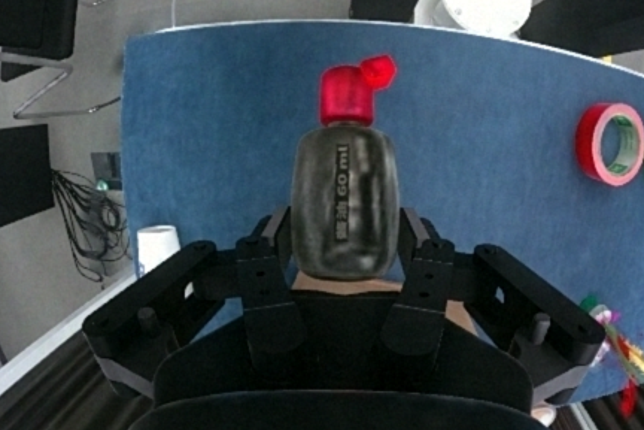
Operator question: how far should I jog the arm left/right and up/down to center on the colourful toy at pixel (632, 365)? No need to be exact. Reply in plain English. The offset is 13 inches to the right and 8 inches down.
What's the distance from my viewpoint to the colourful toy at pixel (632, 365)? No need to be exact. Reply in plain English. Estimated at 9 inches.
